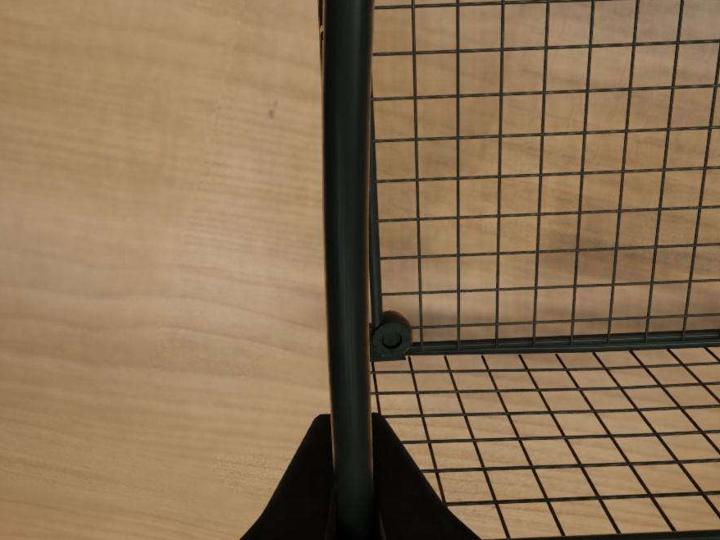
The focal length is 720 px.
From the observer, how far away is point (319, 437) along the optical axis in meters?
0.103

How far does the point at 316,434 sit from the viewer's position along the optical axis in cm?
10.4

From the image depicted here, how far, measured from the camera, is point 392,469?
0.300 ft

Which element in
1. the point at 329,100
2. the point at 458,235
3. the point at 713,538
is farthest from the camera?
the point at 458,235

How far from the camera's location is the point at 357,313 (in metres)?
0.070

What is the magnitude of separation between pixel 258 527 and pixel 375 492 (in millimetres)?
15

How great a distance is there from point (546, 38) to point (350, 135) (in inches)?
6.60

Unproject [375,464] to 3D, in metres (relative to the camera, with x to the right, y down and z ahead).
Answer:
(0.002, 0.025, 0.093)

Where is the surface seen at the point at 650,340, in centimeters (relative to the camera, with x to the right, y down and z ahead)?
(10.1, 2.5, 25.2)

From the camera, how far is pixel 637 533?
0.165 meters

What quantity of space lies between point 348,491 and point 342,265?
0.027 metres

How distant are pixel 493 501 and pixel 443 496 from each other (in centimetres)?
1.3

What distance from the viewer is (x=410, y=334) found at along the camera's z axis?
0.797 ft

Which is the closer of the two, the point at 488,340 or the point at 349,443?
the point at 349,443

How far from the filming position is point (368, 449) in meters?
0.077

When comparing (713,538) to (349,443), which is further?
(713,538)

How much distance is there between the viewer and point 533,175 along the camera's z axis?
226mm
